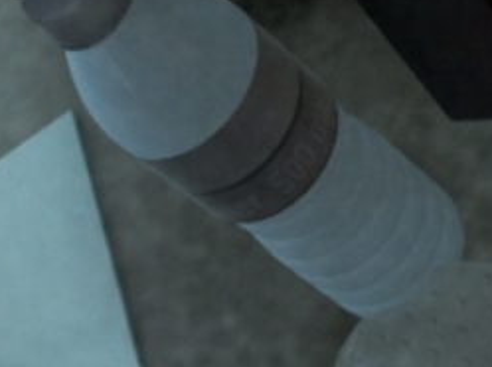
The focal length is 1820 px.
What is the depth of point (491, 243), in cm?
64.1
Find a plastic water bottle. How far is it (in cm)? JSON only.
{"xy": [323, 184], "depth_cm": 57.3}
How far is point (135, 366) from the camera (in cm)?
68.5
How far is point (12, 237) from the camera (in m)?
0.751
